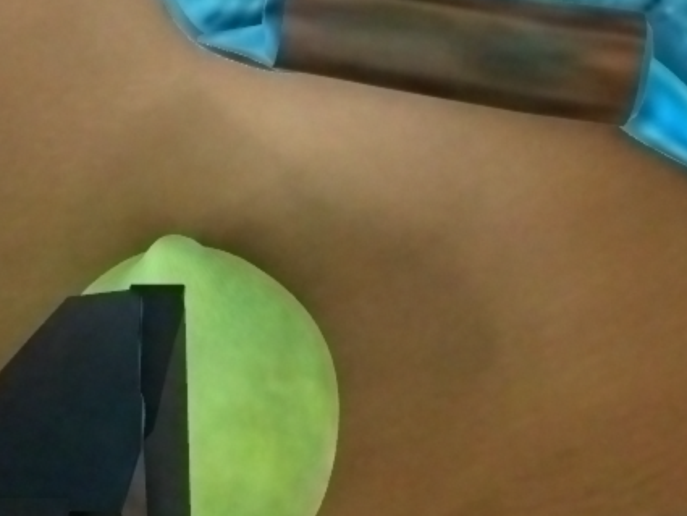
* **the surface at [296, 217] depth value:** 0.257 m
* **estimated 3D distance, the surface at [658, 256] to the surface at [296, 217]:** 0.056 m
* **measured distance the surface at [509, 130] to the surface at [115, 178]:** 0.058 m
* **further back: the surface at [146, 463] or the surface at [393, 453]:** The surface at [393, 453]
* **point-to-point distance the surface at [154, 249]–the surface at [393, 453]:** 0.077 m
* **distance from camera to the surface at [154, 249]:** 0.229 m
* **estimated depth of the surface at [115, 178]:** 0.252 m
